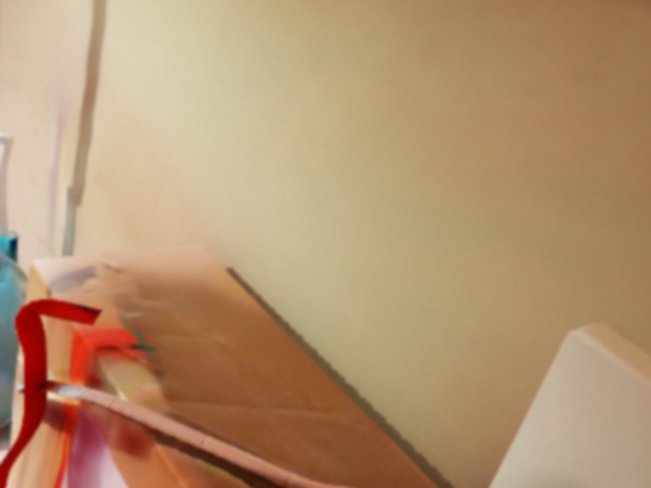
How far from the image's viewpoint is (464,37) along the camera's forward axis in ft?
0.977

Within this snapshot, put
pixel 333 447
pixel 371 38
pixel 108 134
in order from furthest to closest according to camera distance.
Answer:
pixel 108 134 > pixel 371 38 > pixel 333 447

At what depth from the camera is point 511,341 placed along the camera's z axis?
0.985 ft

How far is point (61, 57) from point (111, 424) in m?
0.319

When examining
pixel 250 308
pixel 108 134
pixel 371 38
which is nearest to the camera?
pixel 371 38

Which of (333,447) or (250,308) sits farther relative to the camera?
(250,308)

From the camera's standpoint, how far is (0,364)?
0.483 metres

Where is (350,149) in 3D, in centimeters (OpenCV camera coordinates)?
(1.1, -4.1, 34.7)

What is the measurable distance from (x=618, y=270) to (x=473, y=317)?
0.063 meters

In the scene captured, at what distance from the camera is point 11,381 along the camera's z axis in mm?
493

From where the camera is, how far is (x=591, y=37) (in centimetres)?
26.3

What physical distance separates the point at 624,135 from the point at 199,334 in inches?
7.47

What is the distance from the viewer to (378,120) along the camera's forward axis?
33.4cm

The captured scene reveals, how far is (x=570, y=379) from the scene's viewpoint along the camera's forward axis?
0.874ft

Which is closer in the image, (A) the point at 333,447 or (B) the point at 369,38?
(A) the point at 333,447

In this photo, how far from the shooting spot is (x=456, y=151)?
0.307 metres

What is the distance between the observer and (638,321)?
264 millimetres

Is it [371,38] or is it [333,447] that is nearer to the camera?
[333,447]

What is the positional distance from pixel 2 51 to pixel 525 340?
48.8 centimetres

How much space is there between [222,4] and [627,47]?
0.215 m

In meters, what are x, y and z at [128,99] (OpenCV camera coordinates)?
(-0.121, -0.089, 0.477)

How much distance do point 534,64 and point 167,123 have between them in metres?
0.237

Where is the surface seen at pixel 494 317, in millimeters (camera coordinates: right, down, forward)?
(64, 28, 304)
